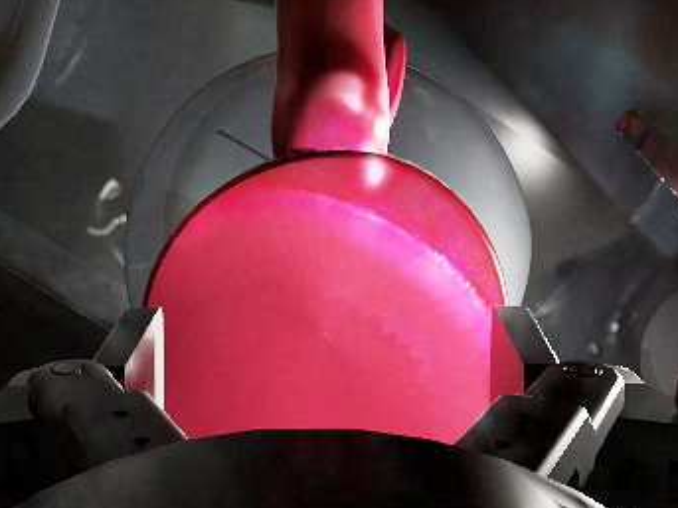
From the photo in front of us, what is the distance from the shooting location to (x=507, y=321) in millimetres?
182

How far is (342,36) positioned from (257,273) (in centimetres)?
5.3

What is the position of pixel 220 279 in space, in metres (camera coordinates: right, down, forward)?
(-0.025, 0.005, 0.217)

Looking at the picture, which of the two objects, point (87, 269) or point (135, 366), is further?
point (87, 269)

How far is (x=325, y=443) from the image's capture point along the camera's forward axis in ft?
0.21

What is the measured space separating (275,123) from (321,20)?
0.02 metres

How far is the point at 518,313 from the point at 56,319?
30.1cm

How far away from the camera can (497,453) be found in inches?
4.48

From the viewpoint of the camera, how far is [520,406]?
12.8cm

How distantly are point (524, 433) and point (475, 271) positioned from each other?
0.10m

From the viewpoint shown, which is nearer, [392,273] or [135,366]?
[135,366]

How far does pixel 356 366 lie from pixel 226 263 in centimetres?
3.6

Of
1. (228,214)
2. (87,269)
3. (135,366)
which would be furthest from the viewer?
(87,269)

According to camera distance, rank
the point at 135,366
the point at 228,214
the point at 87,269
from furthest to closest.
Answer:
1. the point at 87,269
2. the point at 228,214
3. the point at 135,366

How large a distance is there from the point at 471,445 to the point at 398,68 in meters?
0.14

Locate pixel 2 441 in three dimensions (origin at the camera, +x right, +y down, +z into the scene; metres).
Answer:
(-0.047, 0.026, 0.144)

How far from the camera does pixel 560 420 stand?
124mm

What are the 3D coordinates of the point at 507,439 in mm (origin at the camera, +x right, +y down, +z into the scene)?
(19, 21, 118)

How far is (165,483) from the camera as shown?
62 millimetres

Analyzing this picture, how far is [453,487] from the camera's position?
0.202 ft

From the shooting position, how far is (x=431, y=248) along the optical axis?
0.710 feet

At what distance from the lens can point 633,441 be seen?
14.5cm
